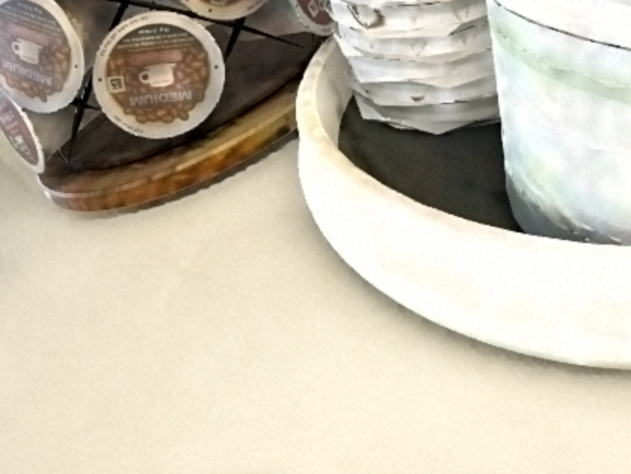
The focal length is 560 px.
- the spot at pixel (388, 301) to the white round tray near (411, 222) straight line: 0.038 m.
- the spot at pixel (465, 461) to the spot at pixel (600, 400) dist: 0.035 m.
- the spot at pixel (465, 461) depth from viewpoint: 0.116 m.
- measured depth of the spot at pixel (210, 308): 0.180 m.
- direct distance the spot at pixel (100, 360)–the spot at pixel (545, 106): 0.156 m.
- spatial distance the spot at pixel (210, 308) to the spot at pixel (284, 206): 0.051 m.
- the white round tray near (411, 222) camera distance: 0.127 m.
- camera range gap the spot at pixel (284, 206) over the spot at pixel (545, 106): 0.102 m.
